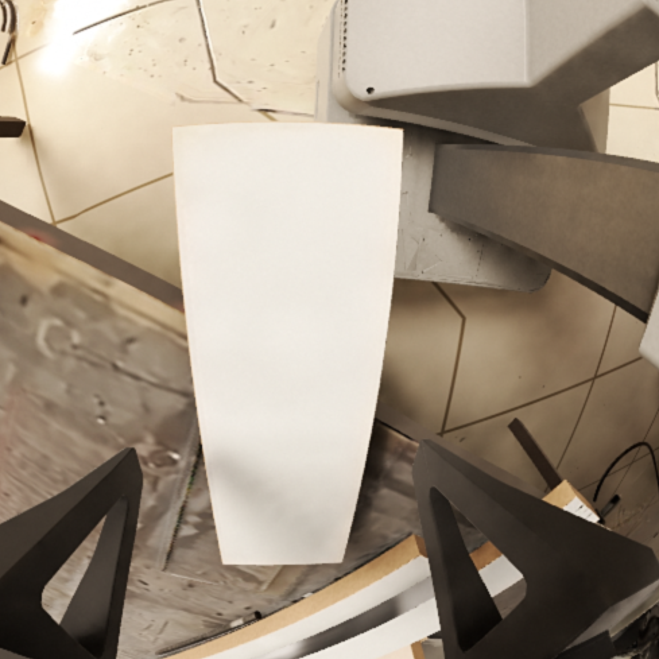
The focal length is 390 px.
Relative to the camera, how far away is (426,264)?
27.26 inches

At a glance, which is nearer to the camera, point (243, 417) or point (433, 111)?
point (243, 417)

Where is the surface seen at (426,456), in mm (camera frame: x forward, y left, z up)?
(107, -29, -36)

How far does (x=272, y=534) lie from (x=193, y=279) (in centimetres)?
12.0

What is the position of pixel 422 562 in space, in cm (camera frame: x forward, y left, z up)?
(18.7, -5.7, -12.7)

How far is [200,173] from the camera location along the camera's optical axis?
92mm

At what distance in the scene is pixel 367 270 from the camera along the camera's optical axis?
111 millimetres

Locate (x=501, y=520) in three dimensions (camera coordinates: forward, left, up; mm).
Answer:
(68, -37, -38)

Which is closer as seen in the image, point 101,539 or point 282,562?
point 101,539

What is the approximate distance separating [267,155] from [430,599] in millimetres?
230

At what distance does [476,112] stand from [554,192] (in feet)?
0.655

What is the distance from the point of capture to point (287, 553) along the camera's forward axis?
0.166 meters

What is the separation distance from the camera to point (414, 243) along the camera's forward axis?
0.670m

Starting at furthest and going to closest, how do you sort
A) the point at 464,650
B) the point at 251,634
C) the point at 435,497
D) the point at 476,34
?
the point at 476,34 > the point at 251,634 > the point at 435,497 > the point at 464,650

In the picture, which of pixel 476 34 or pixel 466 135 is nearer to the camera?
pixel 476 34

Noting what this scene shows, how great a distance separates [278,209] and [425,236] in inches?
24.05

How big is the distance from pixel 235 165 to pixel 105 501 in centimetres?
9.2

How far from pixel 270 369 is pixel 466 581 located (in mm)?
86

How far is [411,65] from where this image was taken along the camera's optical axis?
0.412m

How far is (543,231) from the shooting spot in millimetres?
356

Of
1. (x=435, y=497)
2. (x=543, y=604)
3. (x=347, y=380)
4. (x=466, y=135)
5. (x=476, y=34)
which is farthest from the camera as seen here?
(x=466, y=135)

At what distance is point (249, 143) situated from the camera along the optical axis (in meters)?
0.091

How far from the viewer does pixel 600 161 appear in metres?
0.266
